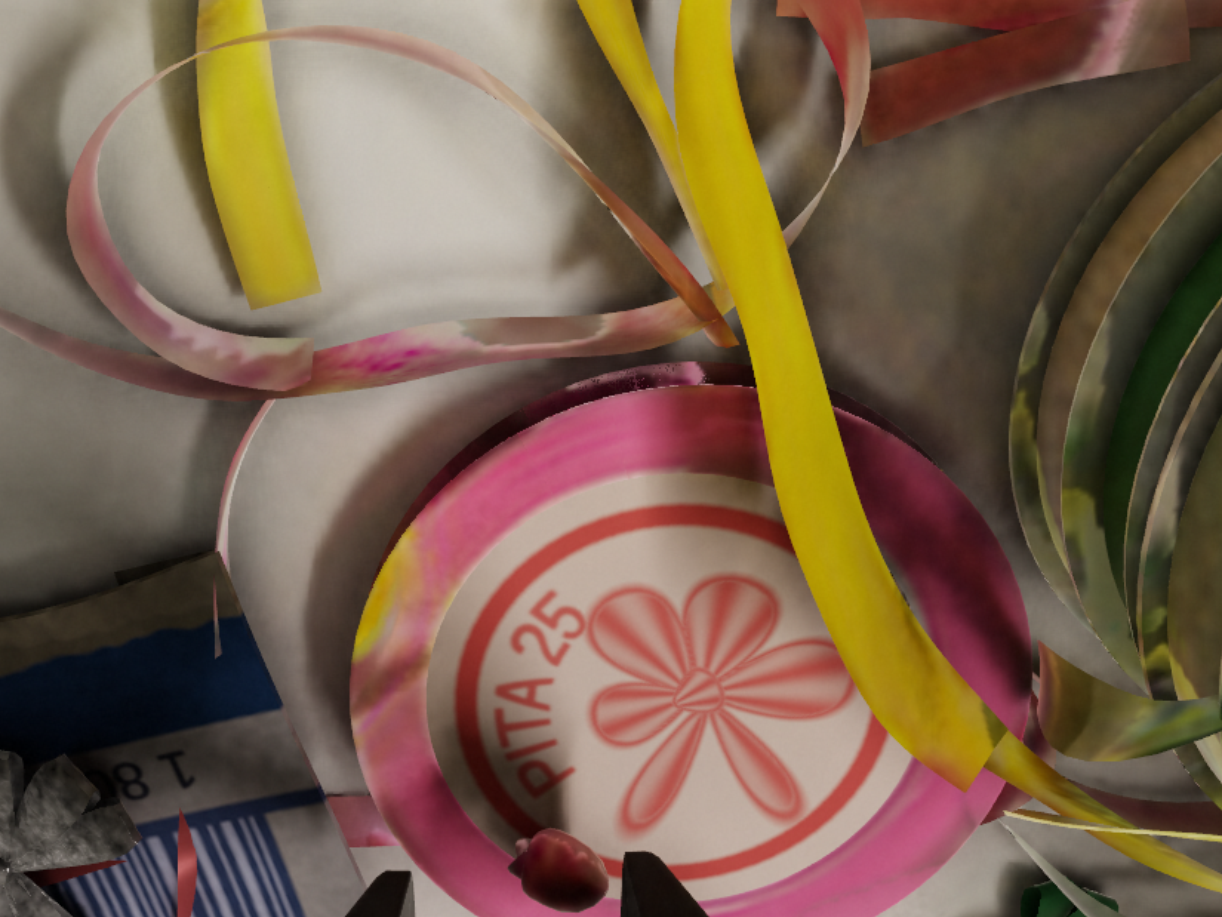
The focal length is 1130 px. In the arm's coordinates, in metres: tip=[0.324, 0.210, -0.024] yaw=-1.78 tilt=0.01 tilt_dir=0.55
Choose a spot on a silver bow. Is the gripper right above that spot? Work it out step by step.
Silver bow: at (62, 796)
Going straight down, the gripper lands at: (517, 875)
Gap right in the image ≈ -0.048 m
Gap up in the image ≈ 0.007 m
Image right, in the arm's axes = (cos(yaw), sin(yaw)) = (cos(-1.78), sin(-1.78)) = (-0.208, -0.978)
Image up, in the arm's axes = (-sin(yaw), cos(yaw)) = (0.978, -0.208)
Move = gap right · image right + gap up · image up = -0.048 · (-0.208, -0.978) + 0.007 · (0.978, -0.208) = (0.017, 0.045) m
New position = tip + move = (0.324, 0.210) + (0.017, 0.045) = (0.341, 0.255) m
Distance to move = √(0.017² + 0.045²) = 0.048 m
Lined up (within 0.02 m)? 0.048 ≥ 0.02, so no
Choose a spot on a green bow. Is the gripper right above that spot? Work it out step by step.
Green bow: at (1050, 916)
Going straight down, the gripper lands at: (517, 875)
Gap right in the image ≈ 0.061 m
Gap up in the image ≈ -0.014 m
Image right, in the arm's axes = (cos(yaw), sin(yaw)) = (cos(-1.78), sin(-1.78)) = (-0.208, -0.978)
Image up, in the arm's axes = (-sin(yaw), cos(yaw)) = (0.978, -0.208)
Move = gap right · image right + gap up · image up = 0.061 · (-0.208, -0.978) + (-0.014) · (0.978, -0.208) = (-0.026, -0.057) m
New position = tip + move = (0.324, 0.210) + (-0.026, -0.057) = (0.298, 0.153) m
Distance to move = √((-0.026)² + (-0.057)²) = 0.063 m
Lined up (within 0.02 m)? 0.063 ≥ 0.02, so no
